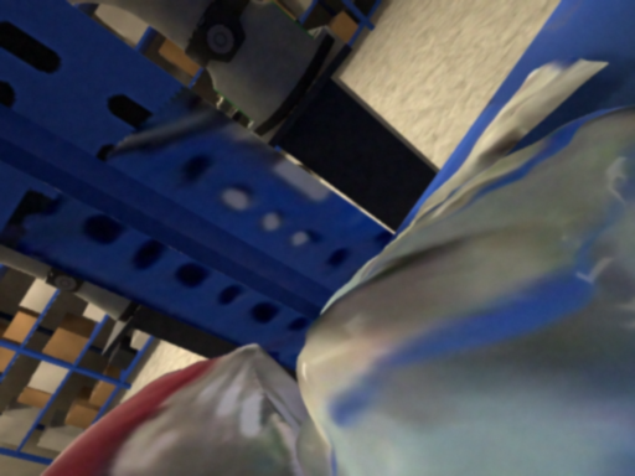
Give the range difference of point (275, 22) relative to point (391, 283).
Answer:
Point (275, 22) is farther by 0.435 m.
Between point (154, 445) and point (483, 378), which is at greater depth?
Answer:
Point (154, 445) is the farther one.
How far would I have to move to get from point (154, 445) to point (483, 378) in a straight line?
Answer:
I get 0.111 m.
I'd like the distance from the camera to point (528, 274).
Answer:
It's about 0.071 m away.
